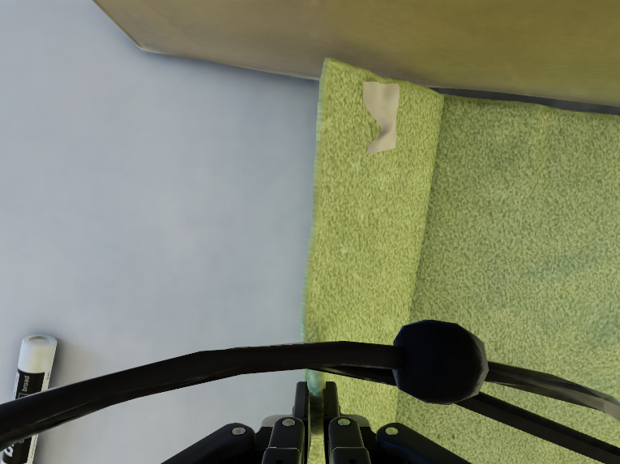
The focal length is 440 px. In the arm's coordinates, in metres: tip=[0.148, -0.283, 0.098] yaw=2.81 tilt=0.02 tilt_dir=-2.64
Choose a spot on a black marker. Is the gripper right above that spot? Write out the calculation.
Black marker: at (30, 380)
Where the gripper would land: (314, 348)
Error right in the picture ≈ -0.173 m
Error up in the picture ≈ -0.012 m
Picture right, in the arm's axes = (cos(yaw), sin(yaw)) = (cos(2.81), sin(2.81)) = (-0.946, 0.326)
Picture up, in the arm's axes = (-sin(yaw), cos(yaw)) = (-0.326, -0.946)
Move = error right × picture right + error up × picture up = -0.173 × (-0.946, 0.326) + (-0.012) × (-0.326, -0.946) = (0.168, -0.045) m
New position = tip + move = (0.148, -0.283) + (0.168, -0.045) = (0.316, -0.328) m
Distance to move = √(0.168² + (-0.045)²) = 0.174 m
Lined up (within 0.02 m)? 0.174 ≥ 0.02, so no
